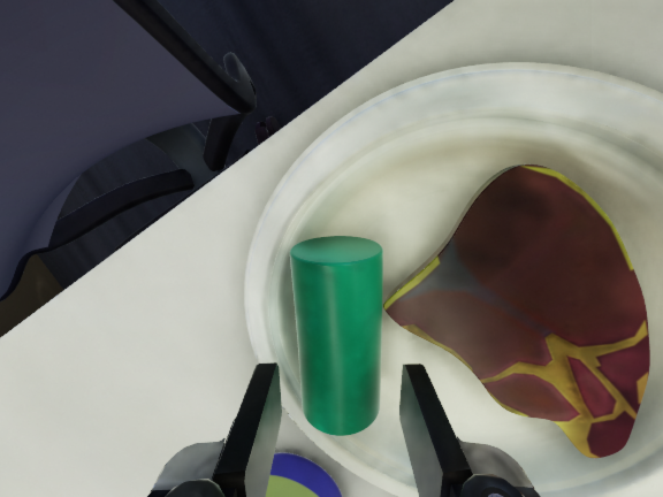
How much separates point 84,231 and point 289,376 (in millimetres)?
607

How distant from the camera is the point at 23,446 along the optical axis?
0.740 ft

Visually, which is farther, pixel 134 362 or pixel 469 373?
pixel 134 362

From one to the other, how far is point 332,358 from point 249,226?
62mm

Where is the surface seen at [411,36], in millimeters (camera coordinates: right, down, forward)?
(24, -62, 89)

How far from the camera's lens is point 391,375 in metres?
0.12

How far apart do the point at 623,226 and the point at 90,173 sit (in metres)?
1.41

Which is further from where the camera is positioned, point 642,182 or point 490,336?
point 490,336

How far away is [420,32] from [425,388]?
0.330 ft

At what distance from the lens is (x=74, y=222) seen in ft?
1.76

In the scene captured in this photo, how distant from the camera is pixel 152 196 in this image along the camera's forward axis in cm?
59.6

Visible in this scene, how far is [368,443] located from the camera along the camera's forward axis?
4.79 inches

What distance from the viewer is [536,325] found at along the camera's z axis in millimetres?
90

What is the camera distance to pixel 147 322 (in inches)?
6.04

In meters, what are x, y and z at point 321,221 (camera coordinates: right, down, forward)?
(-0.003, -0.009, 0.103)

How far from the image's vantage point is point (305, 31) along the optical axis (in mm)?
780

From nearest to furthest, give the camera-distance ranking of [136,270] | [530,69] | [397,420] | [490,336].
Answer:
[530,69] → [490,336] → [397,420] → [136,270]
